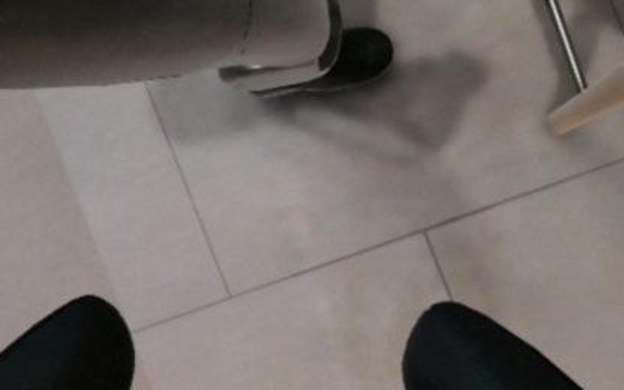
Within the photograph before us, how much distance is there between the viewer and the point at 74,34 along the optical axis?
0.714 feet

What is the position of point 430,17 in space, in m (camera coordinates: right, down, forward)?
(0.150, -0.225, 0.809)

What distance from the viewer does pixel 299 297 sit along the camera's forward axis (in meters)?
0.904

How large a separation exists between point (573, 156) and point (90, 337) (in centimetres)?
77.4

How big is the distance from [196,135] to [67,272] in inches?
12.57

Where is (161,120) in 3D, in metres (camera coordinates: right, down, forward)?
(-0.221, -0.110, 0.928)

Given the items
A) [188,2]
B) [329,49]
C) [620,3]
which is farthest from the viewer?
[620,3]

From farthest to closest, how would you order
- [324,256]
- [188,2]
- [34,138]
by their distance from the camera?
[34,138], [324,256], [188,2]

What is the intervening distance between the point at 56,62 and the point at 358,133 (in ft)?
2.132

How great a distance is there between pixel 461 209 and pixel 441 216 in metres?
0.027

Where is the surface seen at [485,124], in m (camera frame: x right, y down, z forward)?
(0.217, -0.088, 0.808)

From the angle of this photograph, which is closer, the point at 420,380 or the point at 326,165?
the point at 420,380

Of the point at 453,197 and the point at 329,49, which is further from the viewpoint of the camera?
the point at 453,197

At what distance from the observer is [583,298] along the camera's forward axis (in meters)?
0.803

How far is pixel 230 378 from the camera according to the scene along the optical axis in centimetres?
95.0

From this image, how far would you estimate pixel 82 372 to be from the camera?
0.312 feet

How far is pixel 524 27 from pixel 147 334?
0.690m

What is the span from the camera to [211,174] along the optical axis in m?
0.917

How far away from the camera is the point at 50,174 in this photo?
992 millimetres

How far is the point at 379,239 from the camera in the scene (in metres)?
0.863

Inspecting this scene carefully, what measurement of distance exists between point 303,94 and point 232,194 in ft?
0.579

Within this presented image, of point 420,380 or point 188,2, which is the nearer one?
point 420,380

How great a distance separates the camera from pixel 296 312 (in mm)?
908
